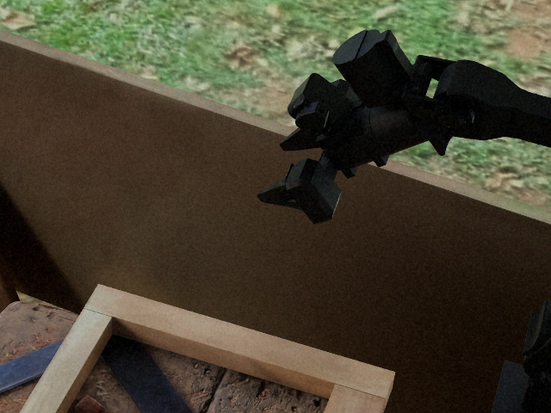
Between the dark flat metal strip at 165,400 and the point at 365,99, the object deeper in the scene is the dark flat metal strip at 165,400.
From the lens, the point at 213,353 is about 1.75 m away.
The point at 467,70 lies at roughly 1.47 m from the camera.
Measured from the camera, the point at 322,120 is 1.50 m away.
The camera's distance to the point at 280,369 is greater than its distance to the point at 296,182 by 0.23 m.
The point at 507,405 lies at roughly 1.75 m from the camera.
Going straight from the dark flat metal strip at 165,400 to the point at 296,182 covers 0.37 m.
